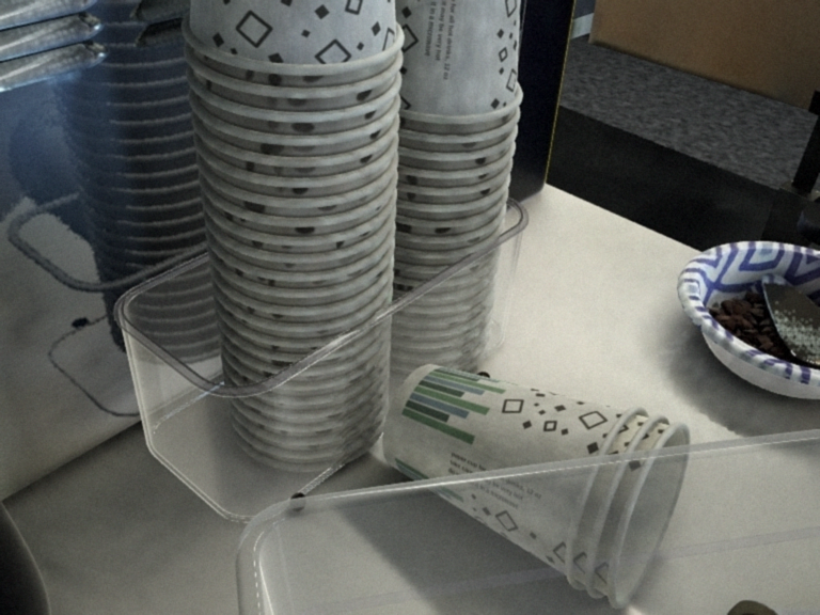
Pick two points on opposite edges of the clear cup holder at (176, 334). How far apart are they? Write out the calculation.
Actual size: about 22.4 cm
Edges: (139, 410), (508, 315)
Size in the image = sqrt((508 - 139)^2 + (410 - 315)^2) = 381 px
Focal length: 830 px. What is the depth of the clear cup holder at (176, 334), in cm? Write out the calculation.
Distance = focal length * actual size / size in the image = 830 * 22.4 / 381 = 48.8 cm
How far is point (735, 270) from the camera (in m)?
0.585
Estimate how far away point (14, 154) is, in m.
0.345
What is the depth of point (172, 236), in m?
0.427
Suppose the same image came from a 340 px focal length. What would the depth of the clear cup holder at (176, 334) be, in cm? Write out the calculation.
Distance = focal length * actual size / size in the image = 340 * 22.4 / 381 = 20.0 cm
